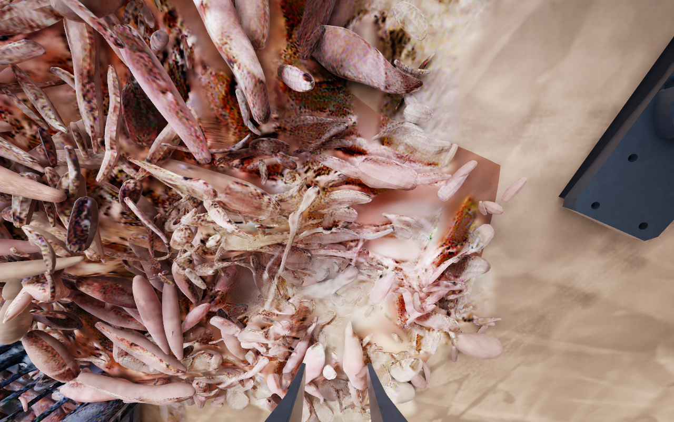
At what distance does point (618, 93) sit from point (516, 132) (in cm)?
7.5

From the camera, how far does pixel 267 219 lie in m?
0.186

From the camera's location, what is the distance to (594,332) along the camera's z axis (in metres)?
0.200

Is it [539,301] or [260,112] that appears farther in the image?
[539,301]

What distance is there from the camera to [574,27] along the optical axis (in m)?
0.154

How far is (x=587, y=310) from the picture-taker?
197mm

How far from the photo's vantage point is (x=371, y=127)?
0.186m

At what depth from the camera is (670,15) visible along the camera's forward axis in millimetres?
146

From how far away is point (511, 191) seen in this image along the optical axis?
11.4 centimetres

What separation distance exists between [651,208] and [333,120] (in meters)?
0.263

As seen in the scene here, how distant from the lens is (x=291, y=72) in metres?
0.134

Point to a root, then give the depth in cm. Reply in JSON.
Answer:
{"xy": [353, 368], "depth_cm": 22.2}

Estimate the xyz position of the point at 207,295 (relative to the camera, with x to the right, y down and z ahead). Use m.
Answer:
(-0.152, 0.098, 0.234)

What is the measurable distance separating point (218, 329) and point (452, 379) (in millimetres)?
285

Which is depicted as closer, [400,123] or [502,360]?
[400,123]

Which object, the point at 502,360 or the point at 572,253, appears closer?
the point at 572,253

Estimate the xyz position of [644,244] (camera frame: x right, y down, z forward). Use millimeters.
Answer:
(275, 30, 178)

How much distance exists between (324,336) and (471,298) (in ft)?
0.549
